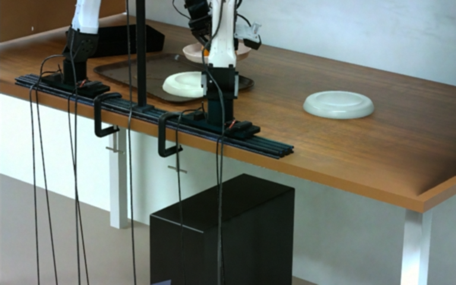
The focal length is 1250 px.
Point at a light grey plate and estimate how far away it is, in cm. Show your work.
Pixel: (340, 107)
Edge pixels: (303, 104), (373, 104)
Apparent span = 373 - 303 = 70 px
Physical span ≈ 17.9 cm
Distance = focal length × physical span / apparent span = 1250 × 17.9 / 70 = 319.6 cm
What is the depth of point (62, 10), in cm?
395.3
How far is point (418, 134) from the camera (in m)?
3.034
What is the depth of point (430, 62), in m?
3.469
